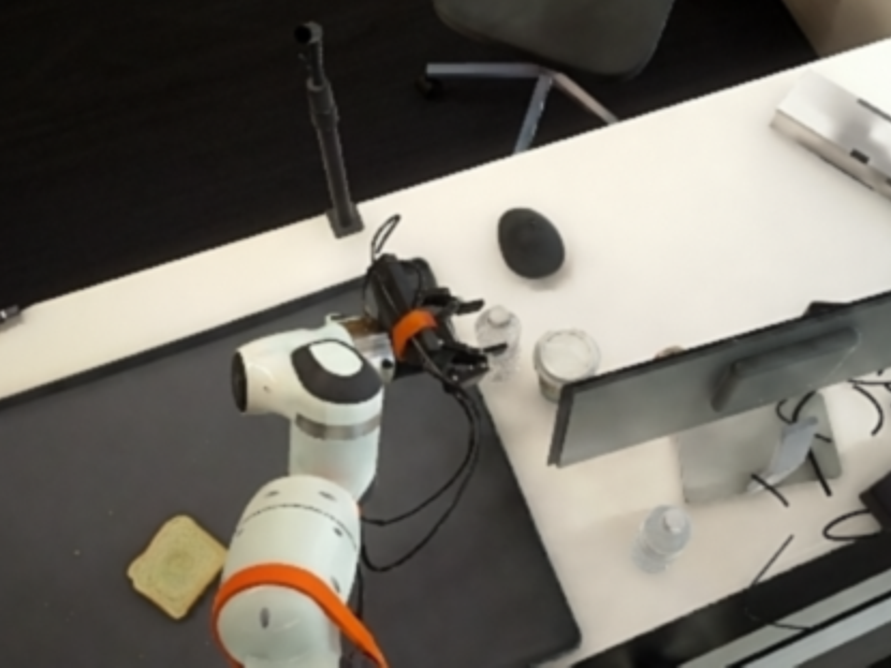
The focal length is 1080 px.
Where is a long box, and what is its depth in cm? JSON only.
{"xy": [866, 157], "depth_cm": 174.4}
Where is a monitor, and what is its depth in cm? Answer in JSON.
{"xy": [806, 353], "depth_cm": 122.7}
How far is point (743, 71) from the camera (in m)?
2.79
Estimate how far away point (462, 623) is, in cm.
142.9
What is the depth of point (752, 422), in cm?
158.2
